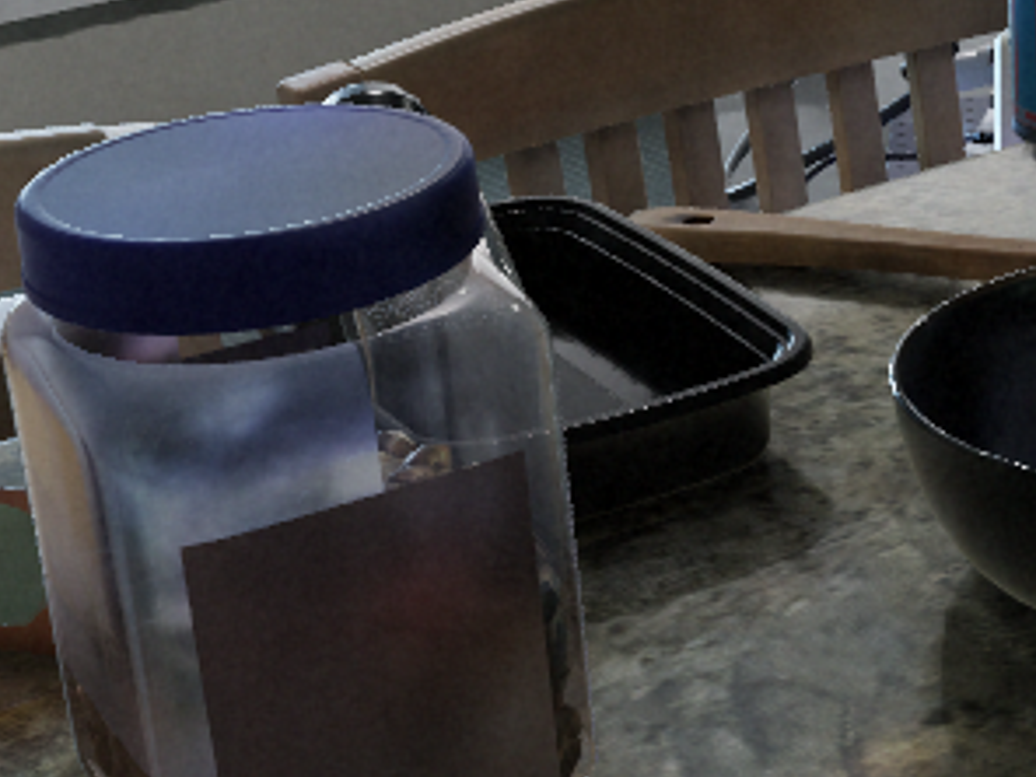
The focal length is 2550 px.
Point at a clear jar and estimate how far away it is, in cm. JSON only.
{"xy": [236, 628], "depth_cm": 59.4}
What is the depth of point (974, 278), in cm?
97.4
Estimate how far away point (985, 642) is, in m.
0.729
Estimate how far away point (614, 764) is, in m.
0.683
